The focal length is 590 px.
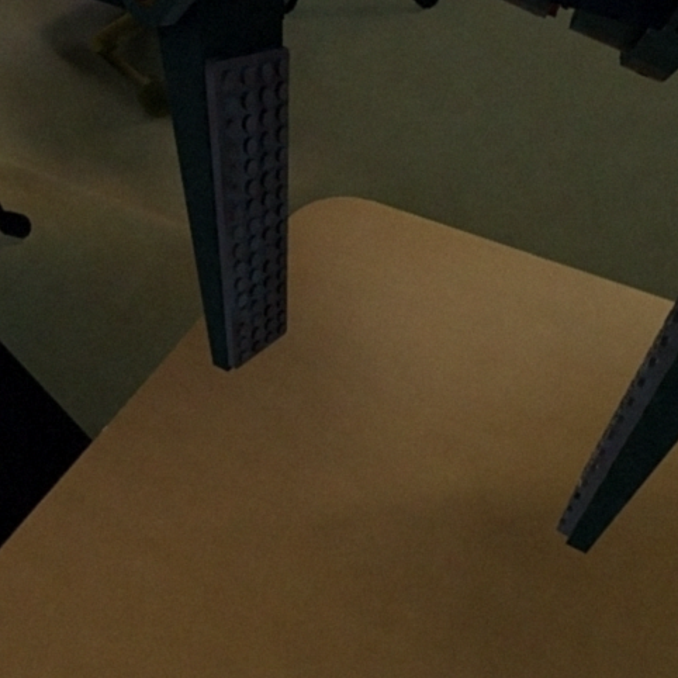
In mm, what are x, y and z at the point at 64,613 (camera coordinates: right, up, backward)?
(-124, -127, -261)

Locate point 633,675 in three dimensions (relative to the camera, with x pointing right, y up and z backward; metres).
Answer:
(0.124, -0.142, -0.214)

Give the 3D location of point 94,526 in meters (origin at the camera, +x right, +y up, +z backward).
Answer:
(-0.118, -0.095, -0.288)

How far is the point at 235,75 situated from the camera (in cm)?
11.9

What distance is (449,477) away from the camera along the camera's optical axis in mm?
284

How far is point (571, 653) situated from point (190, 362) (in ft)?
0.825

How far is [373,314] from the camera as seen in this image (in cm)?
36.0

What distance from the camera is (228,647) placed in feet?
0.794

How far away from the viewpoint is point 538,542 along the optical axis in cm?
25.7

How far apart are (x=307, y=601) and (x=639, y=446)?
19.7 centimetres

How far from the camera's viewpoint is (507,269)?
1.227 ft

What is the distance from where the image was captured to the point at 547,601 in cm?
23.8

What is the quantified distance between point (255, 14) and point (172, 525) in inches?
9.05

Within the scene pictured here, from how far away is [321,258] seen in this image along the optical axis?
396 mm

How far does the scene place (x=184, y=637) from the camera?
24.7cm

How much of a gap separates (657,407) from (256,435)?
244 mm
